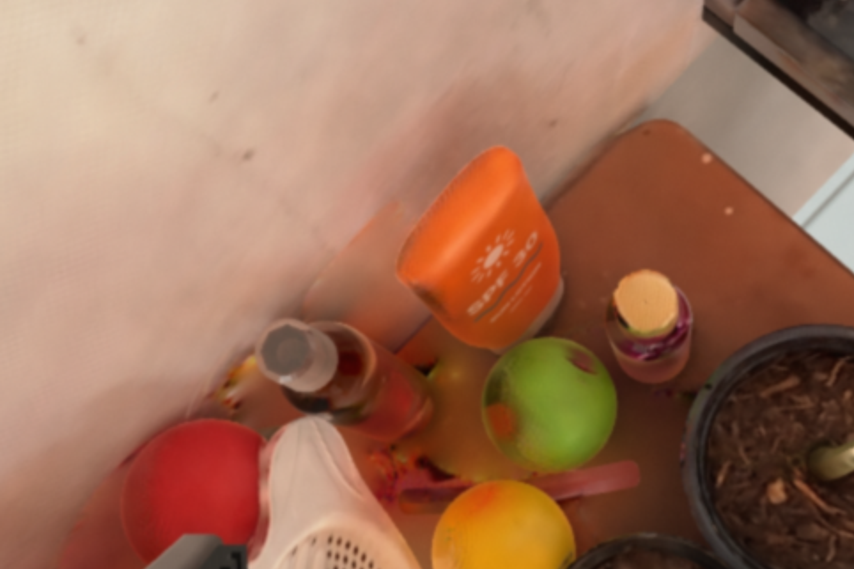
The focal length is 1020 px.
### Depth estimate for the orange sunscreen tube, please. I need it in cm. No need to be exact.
43 cm

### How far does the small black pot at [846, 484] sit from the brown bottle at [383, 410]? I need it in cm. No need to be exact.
22 cm

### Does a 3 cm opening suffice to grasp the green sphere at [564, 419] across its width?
no

